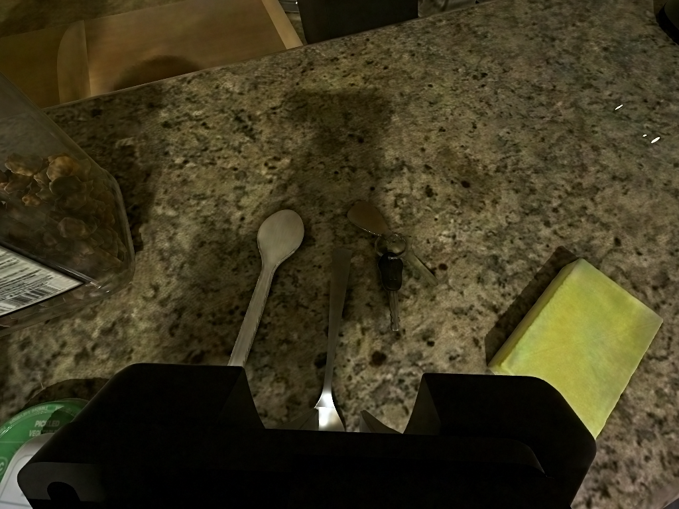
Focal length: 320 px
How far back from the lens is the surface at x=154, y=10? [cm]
52.1
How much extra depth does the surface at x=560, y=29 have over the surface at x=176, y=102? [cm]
6.9
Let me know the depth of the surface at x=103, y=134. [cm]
30.1
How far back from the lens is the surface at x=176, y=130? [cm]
30.5
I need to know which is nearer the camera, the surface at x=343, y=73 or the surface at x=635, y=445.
surface at x=635, y=445
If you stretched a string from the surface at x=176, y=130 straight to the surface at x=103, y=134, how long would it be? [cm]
6.7
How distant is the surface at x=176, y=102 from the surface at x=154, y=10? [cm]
34.9
